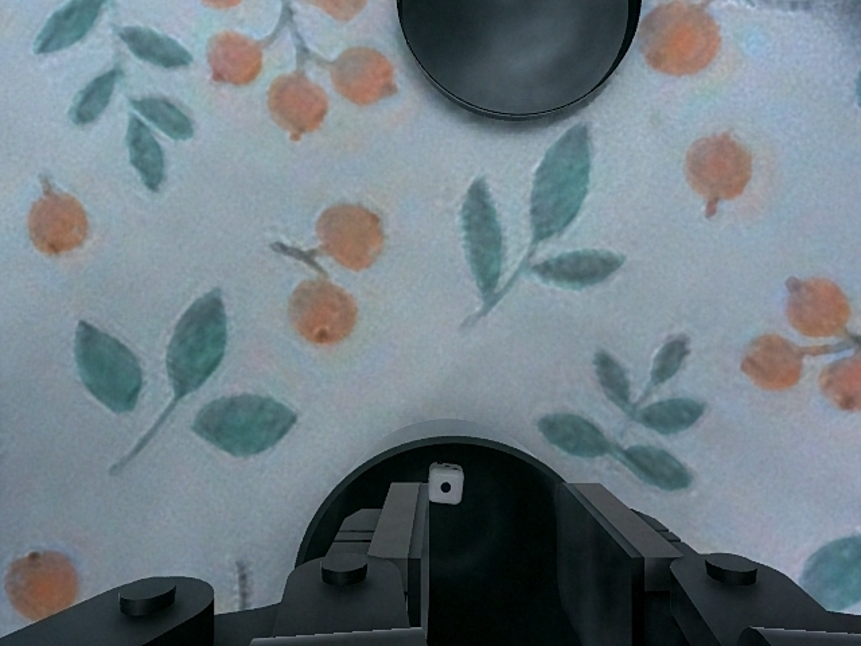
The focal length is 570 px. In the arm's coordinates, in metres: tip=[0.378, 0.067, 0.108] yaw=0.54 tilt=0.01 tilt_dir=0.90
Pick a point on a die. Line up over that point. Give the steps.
Die: pixel (445, 474)
Spot straight below the gripper: (461, 439)
Error right in the picture: about -0.006 m
Error up in the picture: about -0.010 m
Picture right, in the arm's axes = (cos(yaw), sin(yaw)) = (cos(0.54), sin(0.54)) = (0.858, 0.514)
Picture up, in the arm's axes = (-sin(yaw), cos(yaw)) = (-0.514, 0.858)
Move = error right * picture right + error up * picture up = -0.006 * (0.858, 0.514) + (-0.010) * (-0.514, 0.858) = (0.000, -0.012) m
New position = tip + move = (0.378, 0.067) + (0.000, -0.012) = (0.378, 0.055) m
Length of the move = sqrt(0.000^2 + (-0.012)^2) = 0.012 m
Lined up before moving (within 0.02 m)? 0.012 < 0.02, so yes
